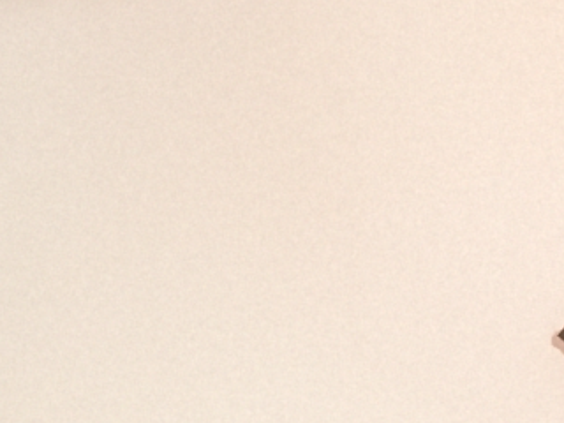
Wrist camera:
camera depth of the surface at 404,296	0.13 meters.
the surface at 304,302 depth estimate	0.13 meters.
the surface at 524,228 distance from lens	0.13 meters.
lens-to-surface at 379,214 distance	0.13 meters.
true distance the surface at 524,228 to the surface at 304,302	0.02 meters.
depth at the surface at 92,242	0.13 meters.
